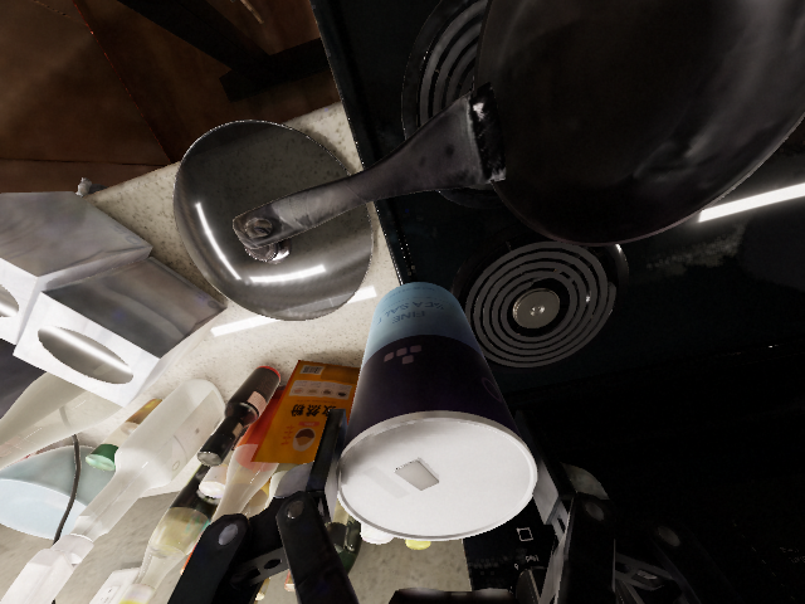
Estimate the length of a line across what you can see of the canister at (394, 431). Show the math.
True size ≈ 7.6 cm
Edge pixels: (339, 458), (496, 383)
Size in the image = √((496 − 339)² + (458 − 383)²) = 174 px
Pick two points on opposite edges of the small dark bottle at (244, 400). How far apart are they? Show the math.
True size ≈ 5.4 cm
Edge pixels: (234, 392), (261, 414)
Size in the image = √((261 − 234)² + (414 − 392)²) = 35 px
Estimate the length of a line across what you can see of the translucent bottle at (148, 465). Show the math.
True size ≈ 8.7 cm
Edge pixels: (123, 443), (168, 483)
Size in the image = √((168 − 123)² + (483 − 443)²) = 60 px
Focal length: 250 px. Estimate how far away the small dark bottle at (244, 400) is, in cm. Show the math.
Distance = focal length × true size ÷ size in the image = 250 × 5.4 ÷ 35 = 38.6 cm
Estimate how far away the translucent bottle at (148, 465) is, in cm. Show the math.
Distance = focal length × true size ÷ size in the image = 250 × 8.7 ÷ 60 = 36.2 cm
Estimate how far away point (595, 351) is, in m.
0.38
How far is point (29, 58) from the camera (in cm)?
65.3
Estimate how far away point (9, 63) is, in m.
0.61
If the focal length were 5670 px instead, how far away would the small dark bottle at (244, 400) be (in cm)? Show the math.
Distance = focal length × true size ÷ size in the image = 5670 × 5.4 ÷ 35 = 874.8 cm
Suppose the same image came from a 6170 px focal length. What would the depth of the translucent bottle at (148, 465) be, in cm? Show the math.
Distance = focal length × true size ÷ size in the image = 6170 × 8.7 ÷ 60 = 894.6 cm
